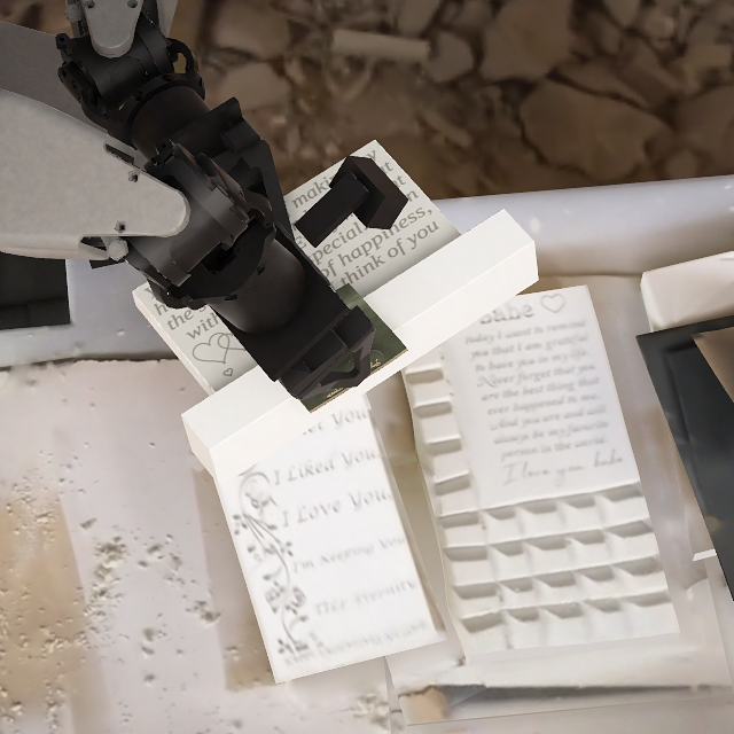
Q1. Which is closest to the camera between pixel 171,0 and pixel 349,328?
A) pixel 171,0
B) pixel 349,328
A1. B)

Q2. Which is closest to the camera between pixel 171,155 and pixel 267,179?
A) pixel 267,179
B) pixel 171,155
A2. B)

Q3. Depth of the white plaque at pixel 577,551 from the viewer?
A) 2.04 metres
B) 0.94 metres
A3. A)

